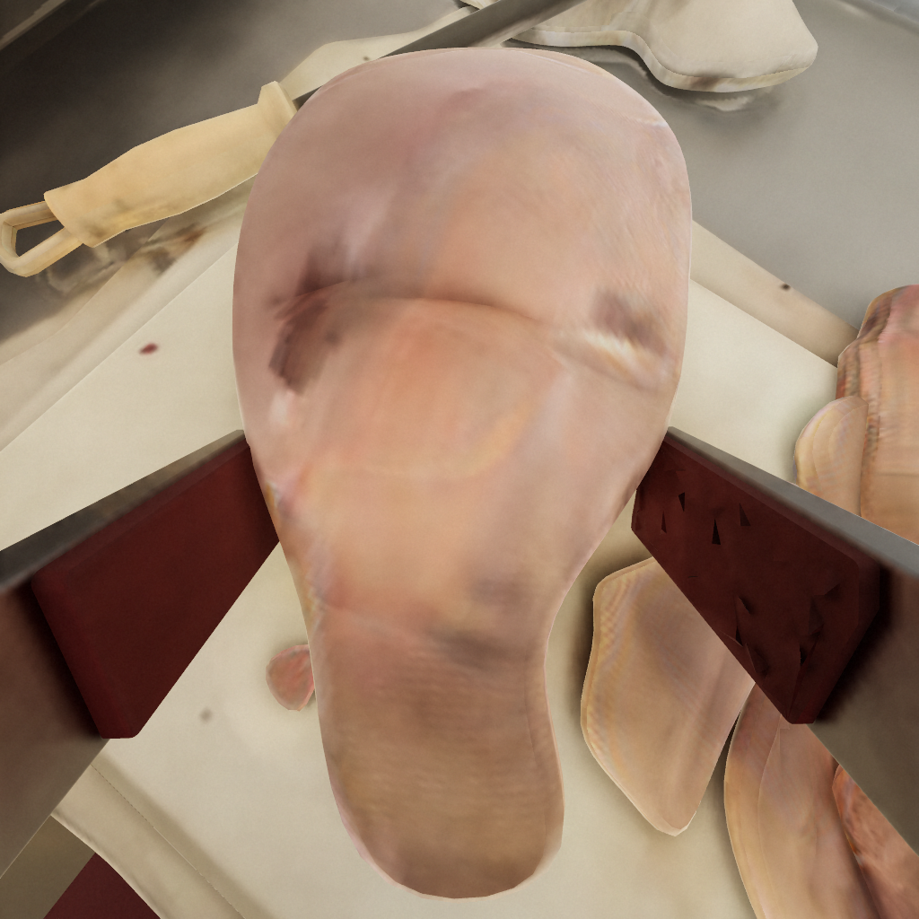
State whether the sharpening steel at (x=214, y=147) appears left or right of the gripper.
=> Left
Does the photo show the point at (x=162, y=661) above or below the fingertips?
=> Below
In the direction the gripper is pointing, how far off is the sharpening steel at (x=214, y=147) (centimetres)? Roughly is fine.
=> 13 centimetres
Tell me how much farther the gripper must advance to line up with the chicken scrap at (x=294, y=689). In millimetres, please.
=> 24 millimetres
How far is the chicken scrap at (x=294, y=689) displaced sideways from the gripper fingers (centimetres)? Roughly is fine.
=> Left by 5 centimetres
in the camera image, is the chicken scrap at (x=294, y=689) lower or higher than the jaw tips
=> Lower
